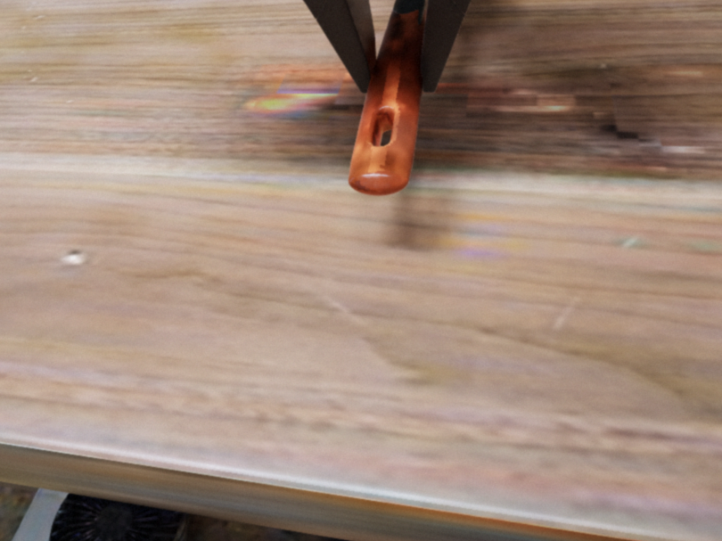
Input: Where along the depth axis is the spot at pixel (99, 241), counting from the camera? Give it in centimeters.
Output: 22 cm
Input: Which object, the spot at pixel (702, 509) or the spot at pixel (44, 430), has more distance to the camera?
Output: the spot at pixel (44, 430)
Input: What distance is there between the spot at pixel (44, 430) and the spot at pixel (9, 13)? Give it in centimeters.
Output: 29 cm
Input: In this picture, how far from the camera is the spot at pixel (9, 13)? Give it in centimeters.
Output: 37 cm
